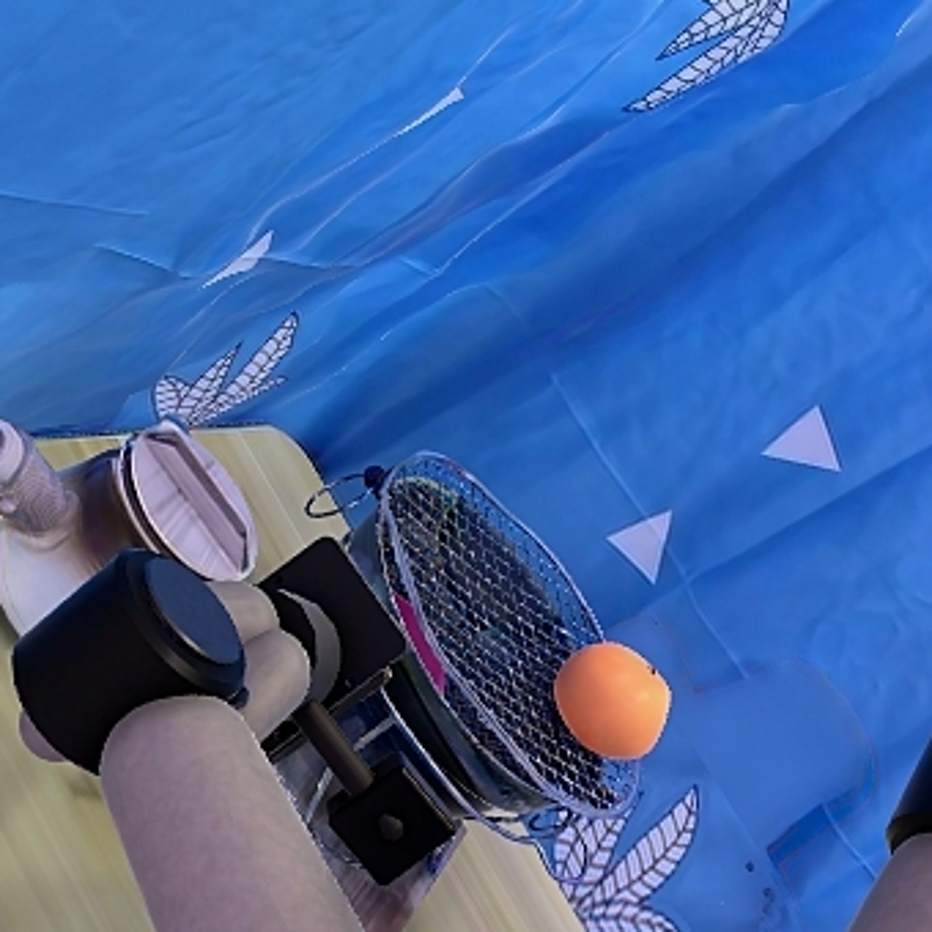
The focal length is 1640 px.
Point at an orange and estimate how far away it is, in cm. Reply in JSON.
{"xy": [623, 683], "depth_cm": 99.1}
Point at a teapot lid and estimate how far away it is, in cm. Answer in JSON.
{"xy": [198, 497], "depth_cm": 89.5}
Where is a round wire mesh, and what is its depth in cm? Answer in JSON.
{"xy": [618, 812], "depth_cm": 100.0}
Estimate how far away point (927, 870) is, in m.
0.506
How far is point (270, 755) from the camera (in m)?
0.732
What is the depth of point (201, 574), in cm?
87.4
